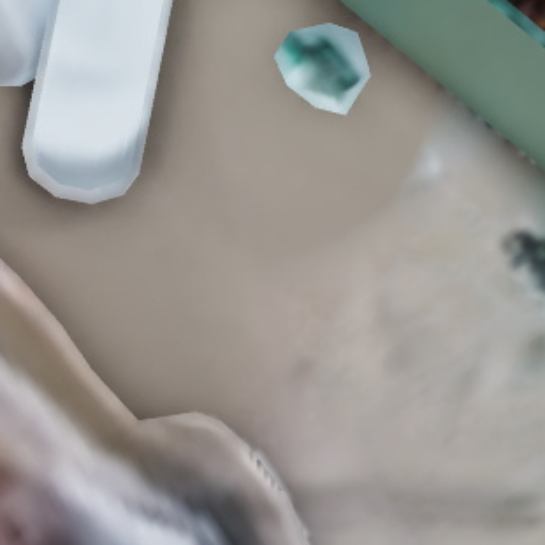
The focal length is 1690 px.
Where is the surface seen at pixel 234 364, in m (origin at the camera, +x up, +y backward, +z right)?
(-0.015, -0.277, -0.006)

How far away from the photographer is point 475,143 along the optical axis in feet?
0.93

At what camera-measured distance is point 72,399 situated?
0.849ft

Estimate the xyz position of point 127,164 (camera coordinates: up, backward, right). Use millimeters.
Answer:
(17, -267, -23)

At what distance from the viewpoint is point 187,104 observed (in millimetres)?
277

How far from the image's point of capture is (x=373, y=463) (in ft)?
0.91

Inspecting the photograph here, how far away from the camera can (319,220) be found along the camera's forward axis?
27.9cm

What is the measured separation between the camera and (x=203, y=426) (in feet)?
0.90

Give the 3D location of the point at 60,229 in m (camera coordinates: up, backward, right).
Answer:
(0.007, -0.275, -0.034)

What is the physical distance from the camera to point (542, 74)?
0.829 ft

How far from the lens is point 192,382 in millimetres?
276

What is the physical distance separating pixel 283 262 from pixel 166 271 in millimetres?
19

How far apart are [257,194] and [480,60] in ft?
0.14

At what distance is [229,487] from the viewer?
264 millimetres
